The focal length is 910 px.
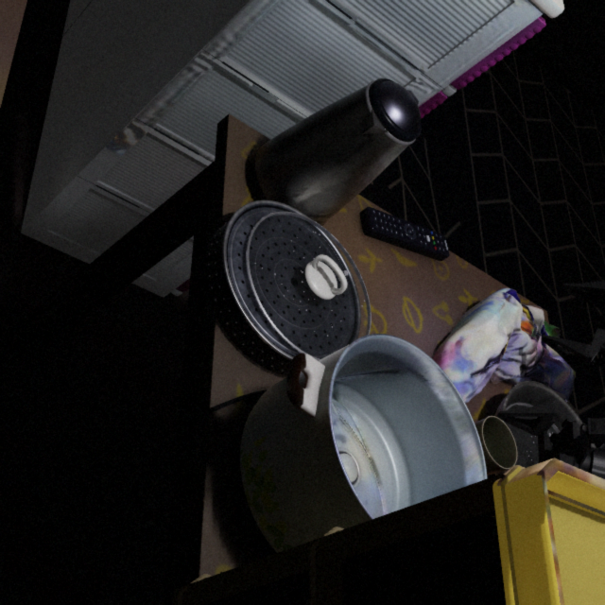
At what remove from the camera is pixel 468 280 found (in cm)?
160.3

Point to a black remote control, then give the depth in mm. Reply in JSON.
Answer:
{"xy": [428, 245], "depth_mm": 1518}

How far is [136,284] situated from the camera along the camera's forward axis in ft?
6.729

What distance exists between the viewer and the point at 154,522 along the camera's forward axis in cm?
183.0

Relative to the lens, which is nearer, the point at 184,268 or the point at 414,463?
the point at 414,463

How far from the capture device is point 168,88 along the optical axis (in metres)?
1.552

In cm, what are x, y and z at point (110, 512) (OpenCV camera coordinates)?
(-37.5, 41.0, 177.0)

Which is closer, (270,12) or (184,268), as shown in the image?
(270,12)

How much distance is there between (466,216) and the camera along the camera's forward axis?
10.358 feet

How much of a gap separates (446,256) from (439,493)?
56.7 centimetres

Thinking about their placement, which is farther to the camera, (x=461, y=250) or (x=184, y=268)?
(x=461, y=250)

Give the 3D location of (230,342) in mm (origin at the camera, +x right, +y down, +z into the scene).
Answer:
(-91, 50, 1140)

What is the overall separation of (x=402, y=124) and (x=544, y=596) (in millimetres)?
724

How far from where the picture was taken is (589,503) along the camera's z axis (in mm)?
698

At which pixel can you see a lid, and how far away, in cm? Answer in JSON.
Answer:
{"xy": [291, 270], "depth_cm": 117.1}

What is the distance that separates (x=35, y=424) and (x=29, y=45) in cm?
93.7

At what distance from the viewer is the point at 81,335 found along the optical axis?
189.7 cm

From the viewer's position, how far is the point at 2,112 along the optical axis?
2009mm

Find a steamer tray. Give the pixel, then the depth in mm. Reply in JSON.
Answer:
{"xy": [231, 265], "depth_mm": 1132}

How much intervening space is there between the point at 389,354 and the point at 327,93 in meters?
0.665
